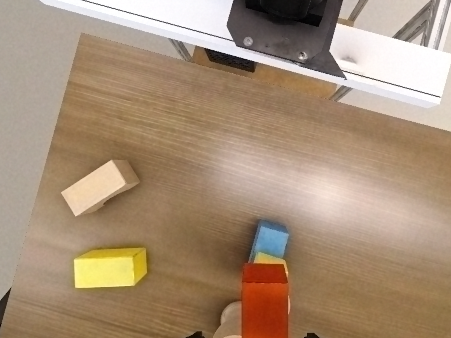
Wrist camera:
Hey, which is nearer the camera, the red block at pixel (265, 320) or the long yellow block at pixel (86, 270)?
The red block
how far between the blue block at pixel (277, 238) and the natural wood arch block at pixel (112, 184)
[cm]
Around 17 cm
Before the grasp: does the long yellow block at pixel (86, 270) fit within a 9.4 cm grip aperture? Return a boolean.
True
Not the length, the width: how wide is the natural wood arch block at pixel (112, 184), in cm?
Around 3 cm
Determine the distance from the long yellow block at pixel (86, 270) to the red block at pixel (265, 320). [cm]
Around 20 cm
